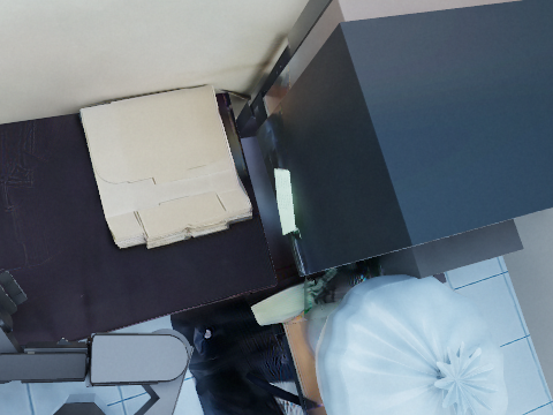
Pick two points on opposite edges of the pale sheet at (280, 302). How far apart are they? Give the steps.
Real size ≈ 17.6 cm
Opposite edges: (253, 314), (303, 293)
Size in pixels = sqrt((303 - 253)^2 + (314 - 293)^2) = 54 px
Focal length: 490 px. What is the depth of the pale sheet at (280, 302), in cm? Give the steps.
Distance = focal length * real size / size in pixels = 490 * 17.6 / 54 = 159.7 cm
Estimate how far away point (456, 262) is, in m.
1.366
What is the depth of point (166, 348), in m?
0.859
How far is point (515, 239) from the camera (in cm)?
143.1
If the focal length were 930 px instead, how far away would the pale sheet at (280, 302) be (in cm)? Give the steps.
Distance = focal length * real size / size in pixels = 930 * 17.6 / 54 = 303.1 cm
